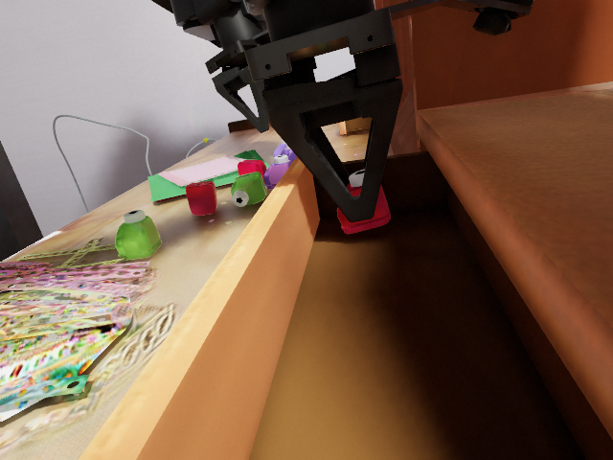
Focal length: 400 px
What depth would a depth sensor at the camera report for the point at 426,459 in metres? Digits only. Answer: 0.111
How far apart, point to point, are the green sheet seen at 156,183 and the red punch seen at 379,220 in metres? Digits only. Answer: 0.382
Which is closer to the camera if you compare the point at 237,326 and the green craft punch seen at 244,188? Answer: point at 237,326
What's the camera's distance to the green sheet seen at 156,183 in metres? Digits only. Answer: 0.526
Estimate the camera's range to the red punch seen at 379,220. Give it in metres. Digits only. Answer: 0.236
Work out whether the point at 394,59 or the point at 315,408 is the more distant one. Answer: point at 394,59
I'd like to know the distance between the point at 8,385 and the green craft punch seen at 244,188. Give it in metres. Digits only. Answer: 0.245
